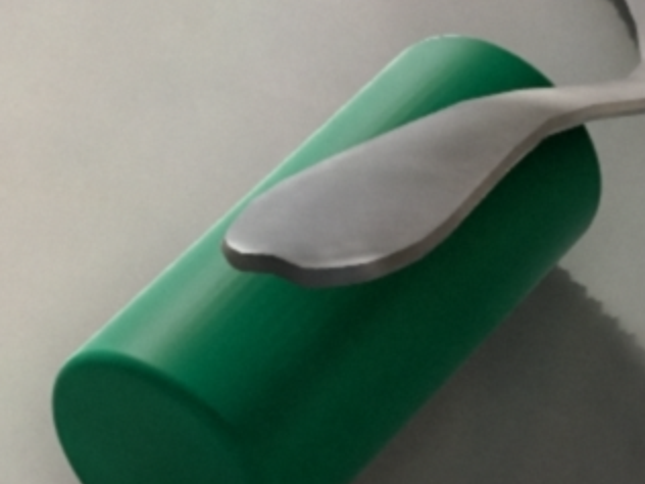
Does pixel x=268, y=401 or pixel x=184, y=188 sit farther from the camera? pixel x=184, y=188
Which is further into the scene, pixel x=531, y=284 or pixel x=311, y=13? pixel x=311, y=13
Pixel x=184, y=188 is how far from pixel x=633, y=203? Measure in inches. 2.1 in
closer to camera: pixel x=227, y=254 or pixel x=633, y=203? pixel x=227, y=254
Compute the norm of the vector from pixel x=268, y=401 to pixel x=311, y=13. Measure in inches. 3.6 in
Give me the range from the camera to pixel x=574, y=419. Measure in inches. 10.4 in
